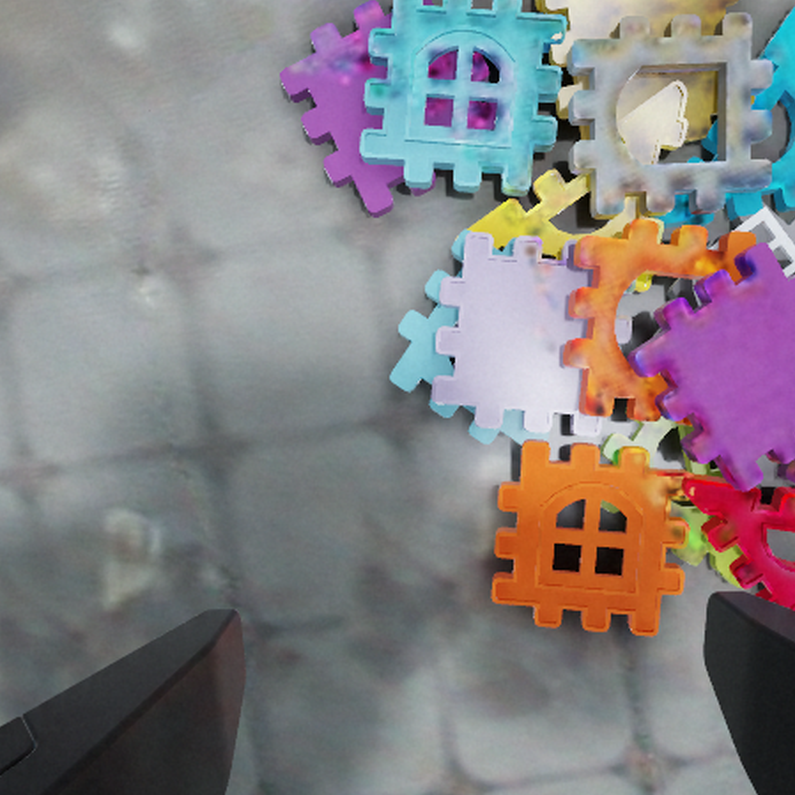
Input: Operator question: how far should I jog the arm left/right and up/down to center on the point at (705, 335)?
Output: right 7.2 cm, up 1.9 cm
Input: How far up or down in the gripper frame must the TCP shift to be aligned with the point at (41, 11)?
Output: up 10.7 cm
Input: Depth of the point at (41, 11) from the viewer?
Output: 25.4 cm
Input: For the point at (41, 11), what's the left/right correction for the gripper?
Output: left 11.6 cm
Input: Report the distance the point at (705, 335) lies ahead of the fingertips along the gripper's heading.
Output: 12.8 cm
